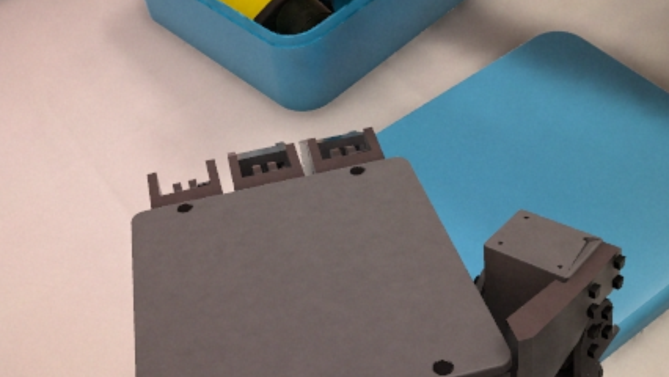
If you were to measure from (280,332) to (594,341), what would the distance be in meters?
0.089

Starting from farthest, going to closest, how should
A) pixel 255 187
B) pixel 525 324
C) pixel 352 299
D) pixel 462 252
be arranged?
pixel 462 252, pixel 255 187, pixel 352 299, pixel 525 324

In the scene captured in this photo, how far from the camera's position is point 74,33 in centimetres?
65.0

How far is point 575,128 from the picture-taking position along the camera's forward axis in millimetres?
514

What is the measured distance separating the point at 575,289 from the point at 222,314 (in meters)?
0.096

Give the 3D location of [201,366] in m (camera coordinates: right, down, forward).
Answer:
(-0.035, 0.047, 0.232)

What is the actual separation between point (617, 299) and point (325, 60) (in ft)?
0.733

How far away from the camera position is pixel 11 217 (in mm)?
538

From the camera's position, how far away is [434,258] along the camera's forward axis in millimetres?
257

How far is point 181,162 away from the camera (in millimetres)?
551

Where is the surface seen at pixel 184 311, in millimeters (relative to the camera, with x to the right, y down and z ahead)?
(-42, 35, 250)

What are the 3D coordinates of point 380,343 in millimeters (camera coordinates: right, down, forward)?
(12, 40, 231)

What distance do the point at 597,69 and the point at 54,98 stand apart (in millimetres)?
359

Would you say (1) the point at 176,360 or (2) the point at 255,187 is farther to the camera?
(2) the point at 255,187

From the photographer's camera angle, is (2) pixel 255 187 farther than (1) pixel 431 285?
Yes

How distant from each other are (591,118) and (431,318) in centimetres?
31.5

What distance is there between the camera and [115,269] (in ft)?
1.649

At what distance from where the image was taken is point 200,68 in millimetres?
608

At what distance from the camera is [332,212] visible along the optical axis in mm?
281

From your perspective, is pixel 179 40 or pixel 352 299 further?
pixel 179 40

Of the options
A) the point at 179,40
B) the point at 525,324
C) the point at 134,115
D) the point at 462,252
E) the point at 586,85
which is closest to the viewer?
the point at 525,324

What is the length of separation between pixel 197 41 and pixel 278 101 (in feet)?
0.277

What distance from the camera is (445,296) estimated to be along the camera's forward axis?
243 millimetres
